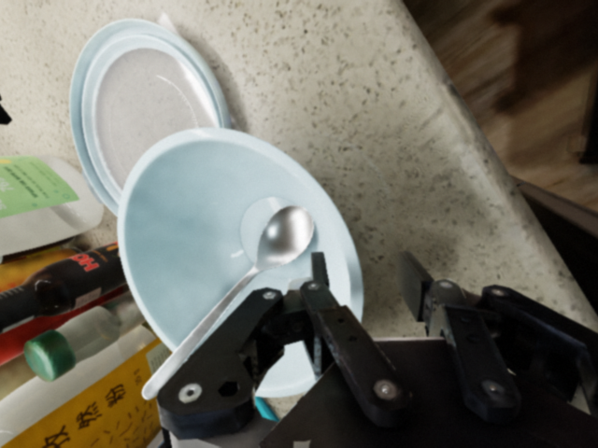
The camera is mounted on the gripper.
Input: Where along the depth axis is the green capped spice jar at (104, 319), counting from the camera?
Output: I'd estimate 0.290 m.
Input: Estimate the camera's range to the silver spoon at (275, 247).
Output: It's roughly 0.250 m from the lens.
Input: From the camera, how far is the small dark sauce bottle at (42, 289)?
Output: Estimated at 0.247 m.
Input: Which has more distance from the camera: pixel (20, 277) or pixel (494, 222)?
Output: My answer is pixel (20, 277).
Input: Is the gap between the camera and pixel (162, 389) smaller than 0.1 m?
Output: yes
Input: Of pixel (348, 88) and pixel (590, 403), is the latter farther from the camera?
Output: no
